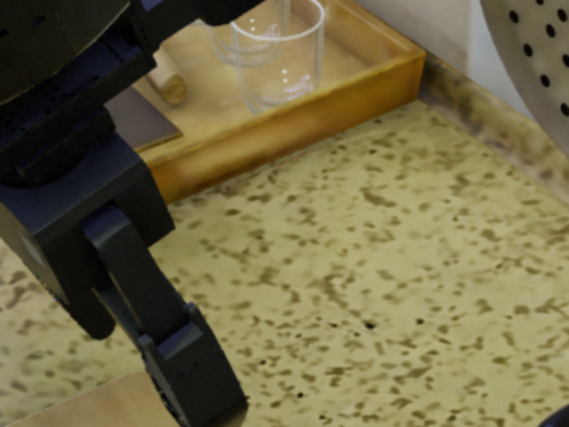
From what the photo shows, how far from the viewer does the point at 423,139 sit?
5.325ft

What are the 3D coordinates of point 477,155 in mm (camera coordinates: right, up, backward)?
(113, 34, -1607)

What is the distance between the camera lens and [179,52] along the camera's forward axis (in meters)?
1.70

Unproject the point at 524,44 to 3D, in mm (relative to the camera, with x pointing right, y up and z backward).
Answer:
(132, 93, -1514)

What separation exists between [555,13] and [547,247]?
13.5 cm

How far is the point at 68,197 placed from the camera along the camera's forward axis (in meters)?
1.09

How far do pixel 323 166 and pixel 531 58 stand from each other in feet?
0.51

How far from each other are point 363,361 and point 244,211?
15.5 centimetres

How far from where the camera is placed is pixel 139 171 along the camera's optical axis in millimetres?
1092

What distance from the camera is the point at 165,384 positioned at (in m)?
1.11

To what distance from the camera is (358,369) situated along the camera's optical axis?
1.45 meters

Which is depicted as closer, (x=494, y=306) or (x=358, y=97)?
(x=494, y=306)

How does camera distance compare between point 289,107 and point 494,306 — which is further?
point 289,107

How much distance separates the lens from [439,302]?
1.49 meters

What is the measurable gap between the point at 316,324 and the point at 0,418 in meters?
0.18

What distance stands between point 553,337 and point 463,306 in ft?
0.18

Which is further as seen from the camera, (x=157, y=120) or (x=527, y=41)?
(x=157, y=120)

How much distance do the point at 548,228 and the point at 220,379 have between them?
0.46 m

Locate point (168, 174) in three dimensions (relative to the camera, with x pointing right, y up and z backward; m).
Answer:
(-0.066, 0.022, -1.558)

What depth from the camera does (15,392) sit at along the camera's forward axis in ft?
4.72

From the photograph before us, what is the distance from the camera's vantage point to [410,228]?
61.00 inches
